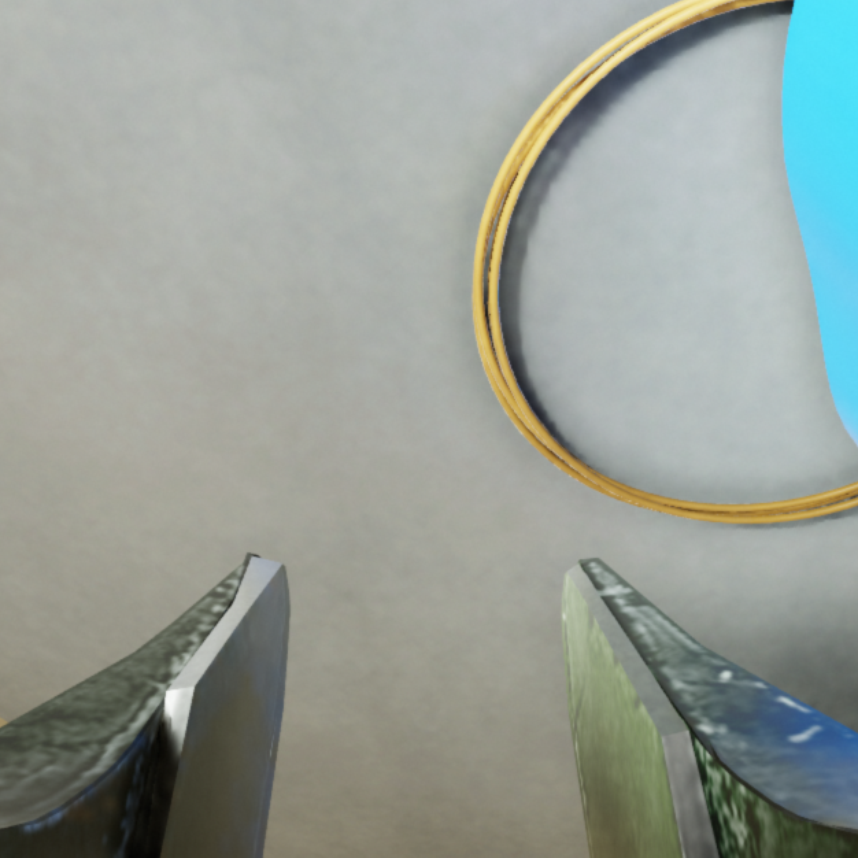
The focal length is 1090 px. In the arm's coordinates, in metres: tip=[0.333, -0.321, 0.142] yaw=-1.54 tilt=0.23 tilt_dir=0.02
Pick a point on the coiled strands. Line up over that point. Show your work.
Coiled strands: pixel (705, 8)
Going straight down, the gripper lands at: (418, 247)
Gap right in the picture: about 0.050 m
Gap up in the picture: about 0.049 m
Picture right, in the arm's axes = (cos(yaw), sin(yaw)) = (cos(-1.54), sin(-1.54)) = (0.031, -1.000)
Picture up, in the arm's axes = (-sin(yaw), cos(yaw)) = (1.000, 0.031)
Move = gap right * picture right + gap up * picture up = 0.050 * (0.031, -1.000) + 0.049 * (1.000, 0.031) = (0.051, -0.048) m
Goal = tip + move = (0.333, -0.321) + (0.051, -0.048) = (0.384, -0.369) m
Length of the move = sqrt(0.051^2 + (-0.048)^2) = 0.070 m
Lined up before moving (within 0.02 m)? 0.070 >= 0.02, so no
